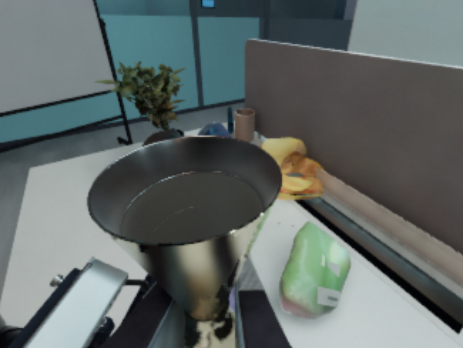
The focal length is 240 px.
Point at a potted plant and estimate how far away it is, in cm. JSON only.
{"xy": [158, 109], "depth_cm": 66.2}
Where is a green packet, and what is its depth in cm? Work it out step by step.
Location: (312, 267)
Edges: (301, 317), (328, 235)
Apparent span = sqrt((328 - 301)**2 + (317 - 235)**2) = 86 px
Physical span ~ 13.6 cm
Distance from the camera = focal length * physical span / apparent span = 240 * 13.6 / 86 = 38.0 cm
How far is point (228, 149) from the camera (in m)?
0.076
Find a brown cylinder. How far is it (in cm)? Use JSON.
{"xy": [241, 129], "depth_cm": 86.0}
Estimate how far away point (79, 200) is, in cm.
59.4
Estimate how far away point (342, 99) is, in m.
0.565
